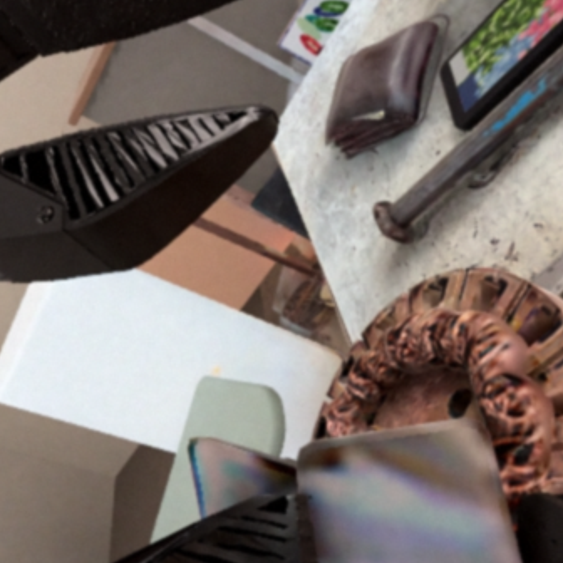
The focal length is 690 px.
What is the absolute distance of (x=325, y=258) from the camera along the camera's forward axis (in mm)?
593

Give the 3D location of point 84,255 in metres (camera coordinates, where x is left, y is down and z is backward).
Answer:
(0.049, -0.007, -0.167)

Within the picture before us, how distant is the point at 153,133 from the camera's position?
16.0cm

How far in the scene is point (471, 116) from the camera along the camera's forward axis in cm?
46.9

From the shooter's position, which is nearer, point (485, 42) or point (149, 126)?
point (149, 126)

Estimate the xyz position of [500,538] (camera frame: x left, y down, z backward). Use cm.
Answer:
(-2.2, 2.5, -7.0)

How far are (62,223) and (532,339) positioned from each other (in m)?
0.143

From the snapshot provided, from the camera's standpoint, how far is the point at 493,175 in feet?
1.438

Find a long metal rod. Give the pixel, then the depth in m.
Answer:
(550,84), 0.402 m

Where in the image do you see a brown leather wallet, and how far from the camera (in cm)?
[387, 106], 54.8 cm

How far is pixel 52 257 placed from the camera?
0.551 feet

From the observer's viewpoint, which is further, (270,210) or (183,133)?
(270,210)

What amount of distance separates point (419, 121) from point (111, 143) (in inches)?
16.45

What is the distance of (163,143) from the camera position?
15.9cm

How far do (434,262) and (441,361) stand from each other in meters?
0.239

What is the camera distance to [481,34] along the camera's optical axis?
0.493m

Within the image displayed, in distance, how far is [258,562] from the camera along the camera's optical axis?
0.052 m

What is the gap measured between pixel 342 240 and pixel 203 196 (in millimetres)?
418

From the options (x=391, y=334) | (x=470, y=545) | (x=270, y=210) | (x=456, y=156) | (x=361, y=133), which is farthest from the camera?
(x=270, y=210)
